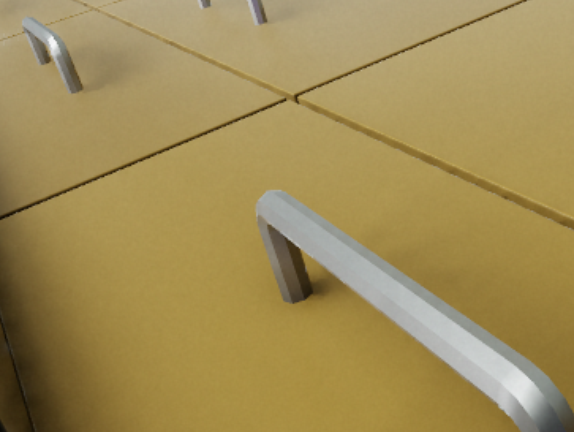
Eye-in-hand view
Input: depth from camera for the spot at <302, 355>
(Unit: centimeters) Round it.
Output: about 22cm
Input: Tell me if the spot at <443, 418> is beyond 30cm from the camera. Answer yes or no.
Output: no
Input: Which is at a greater distance from the camera, the spot at <400, 421> or the spot at <487, 122>?
Output: the spot at <487, 122>
Input: Any idea how far the spot at <268, 396> is from the spot at <400, 421> in centimeters? Round it.
Output: about 4cm
